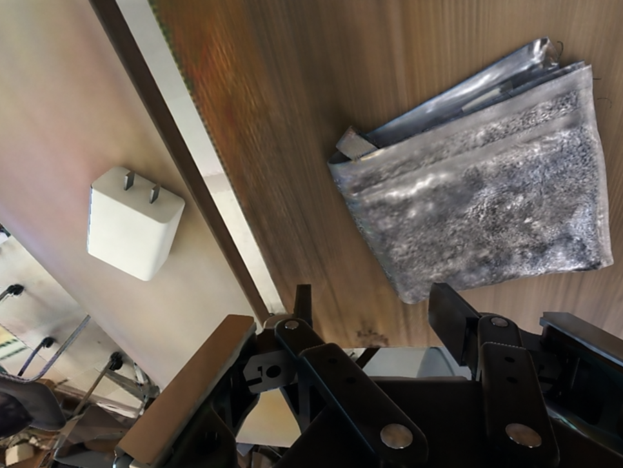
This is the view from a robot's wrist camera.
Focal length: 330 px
distance from fingertips to the grey cloth at (494, 212): 6.2 inches
shift to point the fingers at the spot at pixel (563, 73): 5.2 inches to the right, 4.7 inches up
fingertip aim correction toward the spot at pixel (427, 87): 2.2 inches to the right, 4.5 inches up
required fingertip move to reach the spot at pixel (501, 201): 4.7 inches to the right, 1.4 inches up, 4.0 inches forward
the spot at pixel (427, 87) forward offset from the jaw tips along the tool axis: 4.2 inches
